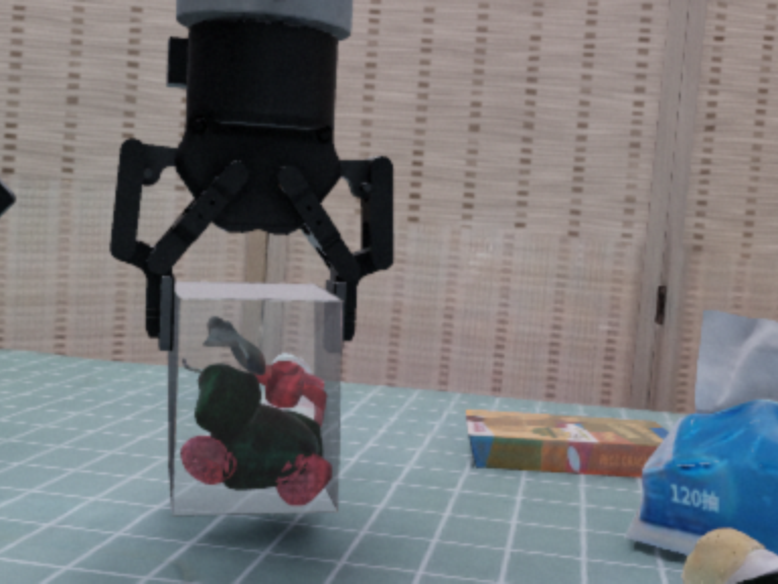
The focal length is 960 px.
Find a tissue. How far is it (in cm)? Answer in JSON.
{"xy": [728, 351], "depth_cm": 52.6}
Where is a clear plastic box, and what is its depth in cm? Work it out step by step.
Position in the image: (254, 432)
Edge pixels: (255, 282), (255, 514)
Apparent span = 514 - 282 = 232 px
True span ≈ 12.1 cm
Distance = focal length × true span / apparent span = 960 × 12.1 / 232 = 50.1 cm
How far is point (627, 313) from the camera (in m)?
1.220
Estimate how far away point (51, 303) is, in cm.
117.9
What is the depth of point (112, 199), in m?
1.185
